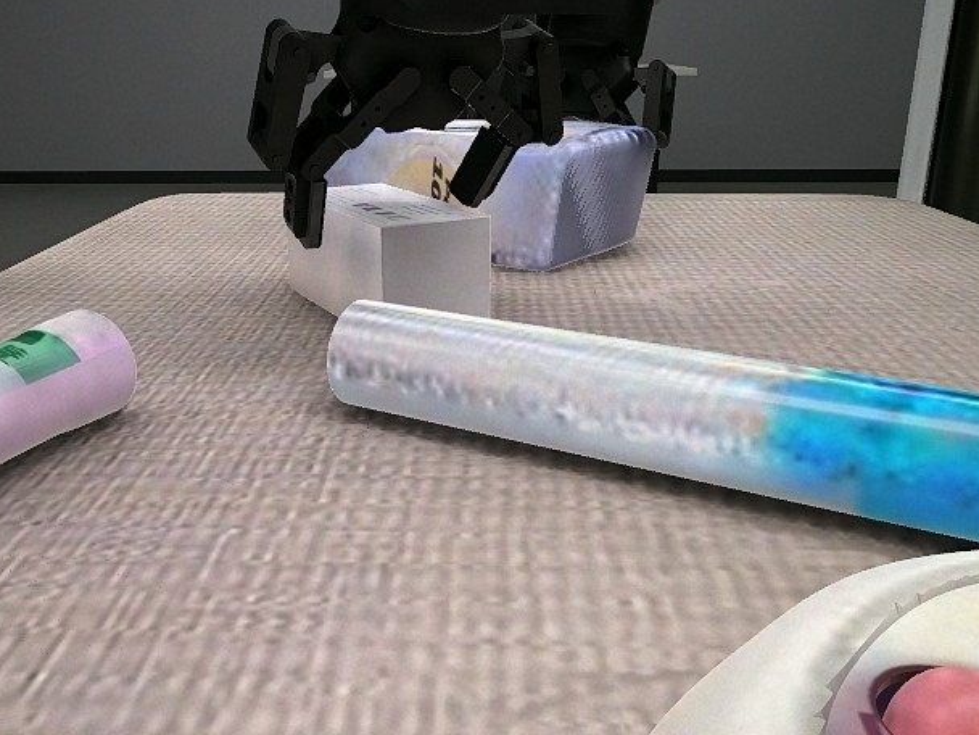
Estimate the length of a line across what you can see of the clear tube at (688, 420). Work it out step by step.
True span ≈ 4.2 cm
Endpoints: (680, 477), (700, 350)
Span in the image = √((700 − 680)² + (477 − 350)²) = 129 px
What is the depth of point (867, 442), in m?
0.266
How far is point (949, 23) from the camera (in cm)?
105.6
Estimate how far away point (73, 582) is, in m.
0.257
